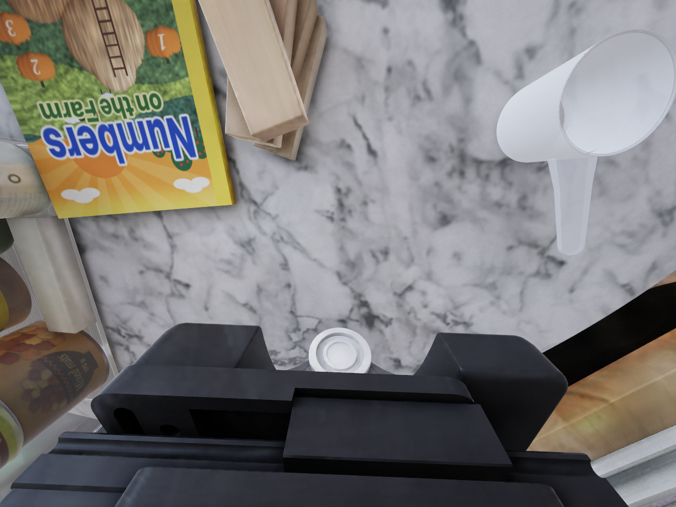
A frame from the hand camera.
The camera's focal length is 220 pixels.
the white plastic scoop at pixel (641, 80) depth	10 cm
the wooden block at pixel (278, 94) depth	9 cm
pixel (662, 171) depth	15 cm
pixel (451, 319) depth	19 cm
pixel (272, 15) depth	9 cm
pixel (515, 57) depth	13 cm
